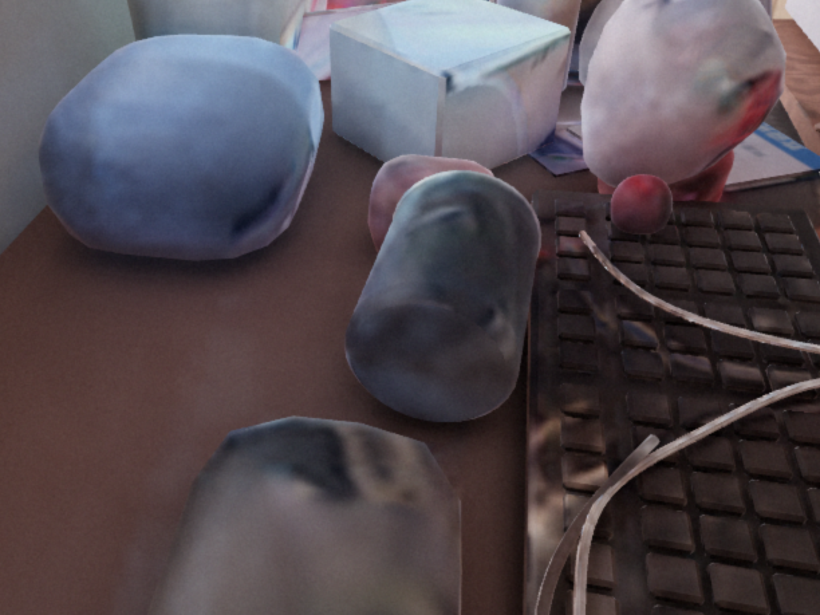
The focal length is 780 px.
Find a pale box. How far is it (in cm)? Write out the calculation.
Position in the image: (405, 56)
Opposite edges: (331, 70), (562, 85)
Apparent size = √((562 − 331)² + (85 − 70)²) = 231 px
True size ≈ 14.8 cm
Distance from the camera = focal length × true size / apparent size = 780 × 14.8 / 231 = 50.0 cm
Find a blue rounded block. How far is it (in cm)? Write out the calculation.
Position in the image: (113, 161)
Opposite edges: (38, 148), (317, 148)
Apparent size = 317 − 38 = 279 px
True size ≈ 15.2 cm
Distance from the camera = focal length × true size / apparent size = 780 × 15.2 / 279 = 42.5 cm
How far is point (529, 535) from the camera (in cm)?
27.3
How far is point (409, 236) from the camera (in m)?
0.33
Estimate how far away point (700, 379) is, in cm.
32.0
